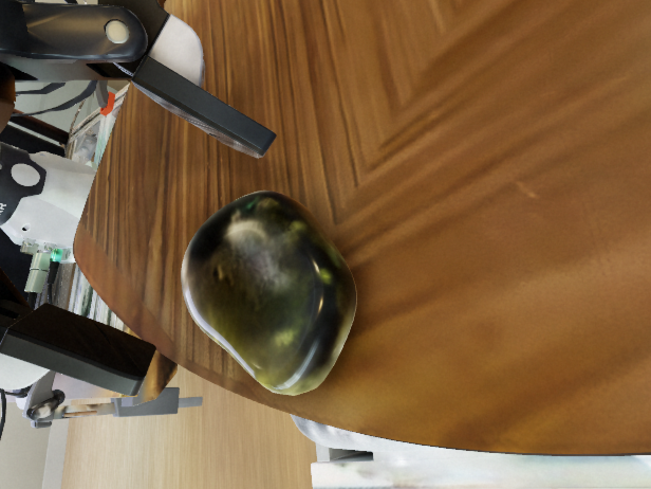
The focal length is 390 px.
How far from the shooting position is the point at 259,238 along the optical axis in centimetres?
11.8

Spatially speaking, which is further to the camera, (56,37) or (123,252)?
(123,252)

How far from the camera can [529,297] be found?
9.2 cm

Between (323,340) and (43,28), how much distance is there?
0.099 meters

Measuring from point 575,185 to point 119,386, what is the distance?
13.1 cm

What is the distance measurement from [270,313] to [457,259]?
5.3 centimetres

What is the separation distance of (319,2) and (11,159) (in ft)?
1.925

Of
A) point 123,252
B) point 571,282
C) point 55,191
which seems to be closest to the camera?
point 571,282

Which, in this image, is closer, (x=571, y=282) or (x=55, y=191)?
(x=571, y=282)

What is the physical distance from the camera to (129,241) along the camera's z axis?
0.203 metres

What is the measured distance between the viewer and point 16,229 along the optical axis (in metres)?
0.575

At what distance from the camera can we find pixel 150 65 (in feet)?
0.317

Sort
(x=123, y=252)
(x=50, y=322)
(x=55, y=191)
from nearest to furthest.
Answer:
(x=50, y=322) < (x=123, y=252) < (x=55, y=191)

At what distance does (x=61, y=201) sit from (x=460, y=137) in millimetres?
651

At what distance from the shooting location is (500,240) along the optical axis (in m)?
0.099

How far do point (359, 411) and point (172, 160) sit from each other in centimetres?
15.4

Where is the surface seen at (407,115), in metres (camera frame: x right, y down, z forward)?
(0.026, -0.041, 0.123)

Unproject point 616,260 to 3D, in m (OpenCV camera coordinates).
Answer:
(0.063, 0.004, 0.084)

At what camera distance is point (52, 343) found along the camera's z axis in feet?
0.343

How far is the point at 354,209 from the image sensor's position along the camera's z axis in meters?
0.126

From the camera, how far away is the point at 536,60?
0.104m

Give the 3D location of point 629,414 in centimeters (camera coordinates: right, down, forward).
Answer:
(6.0, 3.4, 7.7)

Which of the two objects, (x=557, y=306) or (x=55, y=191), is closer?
(x=557, y=306)
